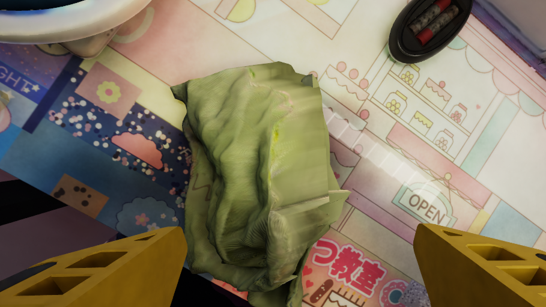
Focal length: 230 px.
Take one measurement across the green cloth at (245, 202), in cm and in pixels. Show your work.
Real size: about 13.6 cm
Endpoints: (184, 208), (350, 193)
Size in pixels = sqrt((350 - 184)^2 + (208 - 193)^2) = 167 px
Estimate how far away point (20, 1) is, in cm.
12.7
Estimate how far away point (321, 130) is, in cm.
17.3
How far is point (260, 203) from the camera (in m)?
0.15
